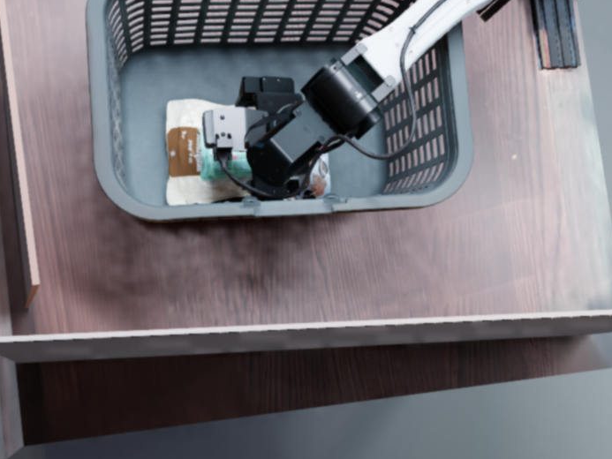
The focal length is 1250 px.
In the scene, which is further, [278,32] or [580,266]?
[580,266]

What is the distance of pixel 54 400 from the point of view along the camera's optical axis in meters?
1.62

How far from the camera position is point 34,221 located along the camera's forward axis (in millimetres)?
1649

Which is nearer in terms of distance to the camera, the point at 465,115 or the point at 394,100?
the point at 465,115

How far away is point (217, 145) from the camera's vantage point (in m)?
1.47

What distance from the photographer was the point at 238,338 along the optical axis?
1.14 metres

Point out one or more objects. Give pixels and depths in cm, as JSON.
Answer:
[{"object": "grey plastic basket", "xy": [214, 72], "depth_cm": 169.0}]

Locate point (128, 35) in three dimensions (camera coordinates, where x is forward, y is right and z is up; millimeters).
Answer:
(1585, -223, 243)

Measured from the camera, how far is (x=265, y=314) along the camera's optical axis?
168.6cm

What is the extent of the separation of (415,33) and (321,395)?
53.7 cm

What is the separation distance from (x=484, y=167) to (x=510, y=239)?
4.29 inches

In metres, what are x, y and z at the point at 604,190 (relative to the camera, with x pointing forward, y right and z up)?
(1.797, 0.430, 0.057)

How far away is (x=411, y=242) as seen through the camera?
1.74 m

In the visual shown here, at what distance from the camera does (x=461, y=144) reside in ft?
4.83

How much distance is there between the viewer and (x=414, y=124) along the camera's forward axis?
1.35 meters

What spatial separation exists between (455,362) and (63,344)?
785mm

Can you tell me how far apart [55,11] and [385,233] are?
53.7 centimetres

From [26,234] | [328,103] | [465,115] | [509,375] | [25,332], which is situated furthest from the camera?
[509,375]
